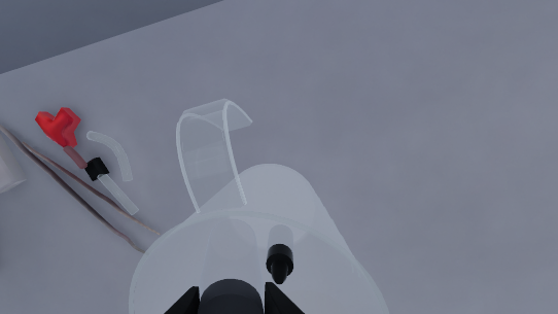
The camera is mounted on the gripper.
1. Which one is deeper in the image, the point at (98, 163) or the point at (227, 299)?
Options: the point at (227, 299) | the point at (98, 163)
the point at (98, 163)
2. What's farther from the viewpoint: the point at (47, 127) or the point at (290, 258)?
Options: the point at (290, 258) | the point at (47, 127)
the point at (47, 127)
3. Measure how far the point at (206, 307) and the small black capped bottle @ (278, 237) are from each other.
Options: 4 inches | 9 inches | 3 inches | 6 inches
4 inches
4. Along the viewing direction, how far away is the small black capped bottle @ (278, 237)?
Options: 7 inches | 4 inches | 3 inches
7 inches
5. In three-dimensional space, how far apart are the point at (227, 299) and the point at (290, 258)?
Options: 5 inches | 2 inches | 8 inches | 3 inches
3 inches
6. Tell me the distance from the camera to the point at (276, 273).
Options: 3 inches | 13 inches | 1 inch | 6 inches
6 inches
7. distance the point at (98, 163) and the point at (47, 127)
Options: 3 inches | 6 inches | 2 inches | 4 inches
2 inches
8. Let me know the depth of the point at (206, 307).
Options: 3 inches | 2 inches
3 inches
